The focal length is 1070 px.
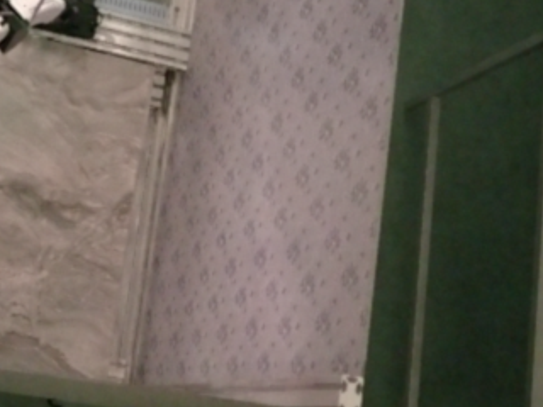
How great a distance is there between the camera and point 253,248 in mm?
1789

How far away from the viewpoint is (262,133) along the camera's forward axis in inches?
73.22

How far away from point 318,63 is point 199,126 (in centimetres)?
54.6

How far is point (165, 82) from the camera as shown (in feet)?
7.836

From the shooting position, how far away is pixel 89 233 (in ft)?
7.238

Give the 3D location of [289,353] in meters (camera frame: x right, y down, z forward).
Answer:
(0.026, 0.221, 1.576)

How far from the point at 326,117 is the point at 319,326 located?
32.3 cm

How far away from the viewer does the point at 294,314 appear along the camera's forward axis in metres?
1.588

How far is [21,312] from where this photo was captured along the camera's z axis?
6.952ft

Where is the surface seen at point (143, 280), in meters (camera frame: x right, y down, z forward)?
(-0.275, 0.166, 2.296)

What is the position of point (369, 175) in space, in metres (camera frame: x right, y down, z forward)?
(0.128, -0.036, 1.461)

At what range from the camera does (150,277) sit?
2.311 meters

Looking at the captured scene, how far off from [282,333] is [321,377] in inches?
8.53

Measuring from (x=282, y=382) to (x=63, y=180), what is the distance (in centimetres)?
87.6

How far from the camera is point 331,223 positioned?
1536 millimetres

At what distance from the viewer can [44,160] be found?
219.5cm
